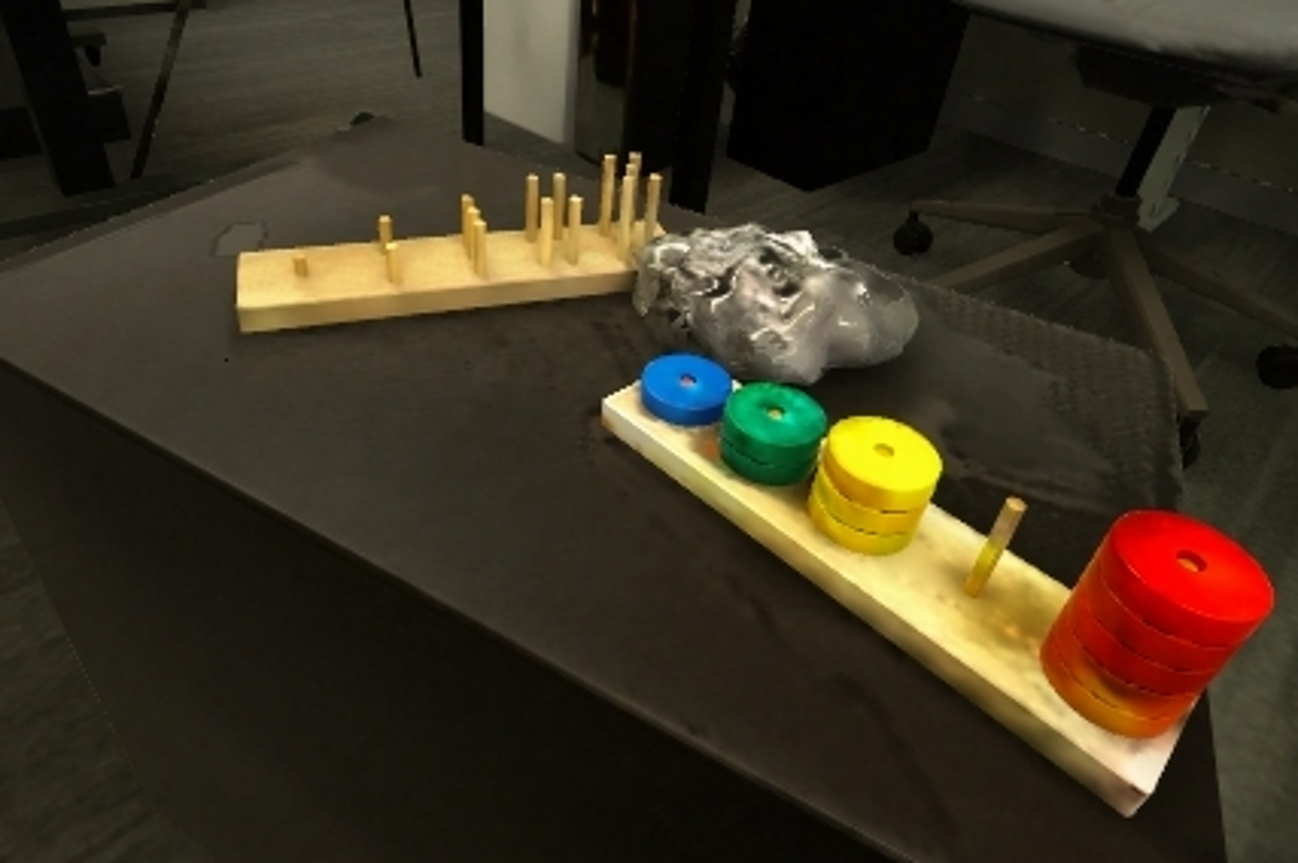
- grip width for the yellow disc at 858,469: 1.4 in
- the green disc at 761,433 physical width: 1.4 in
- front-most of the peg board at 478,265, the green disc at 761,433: The green disc
